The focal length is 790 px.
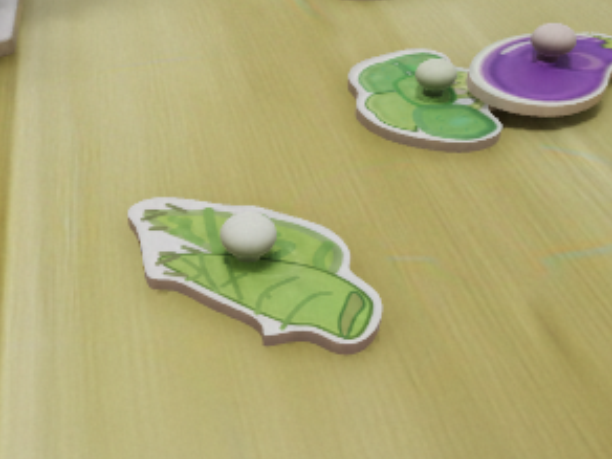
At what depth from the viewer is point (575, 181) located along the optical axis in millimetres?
242

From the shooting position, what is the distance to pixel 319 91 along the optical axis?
28.3cm

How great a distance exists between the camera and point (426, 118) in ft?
0.858

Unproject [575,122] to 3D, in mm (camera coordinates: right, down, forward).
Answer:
(82, -32, 269)

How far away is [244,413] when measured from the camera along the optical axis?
0.164 m

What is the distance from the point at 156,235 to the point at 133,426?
0.205 ft

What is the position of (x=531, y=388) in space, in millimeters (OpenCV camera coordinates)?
(47, 35, 175)

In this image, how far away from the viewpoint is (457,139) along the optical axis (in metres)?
0.252

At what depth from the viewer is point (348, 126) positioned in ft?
0.865

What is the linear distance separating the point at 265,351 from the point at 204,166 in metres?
0.081

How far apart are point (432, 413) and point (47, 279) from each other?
0.100 m

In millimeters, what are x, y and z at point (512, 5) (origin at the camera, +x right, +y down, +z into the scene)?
(79, -87, 345)

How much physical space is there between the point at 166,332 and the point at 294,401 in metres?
0.036

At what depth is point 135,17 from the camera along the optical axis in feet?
1.087

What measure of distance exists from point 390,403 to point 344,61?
0.538 feet

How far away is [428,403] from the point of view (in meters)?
0.170

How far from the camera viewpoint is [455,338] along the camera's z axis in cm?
18.7

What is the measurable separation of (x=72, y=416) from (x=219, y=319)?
1.72 inches
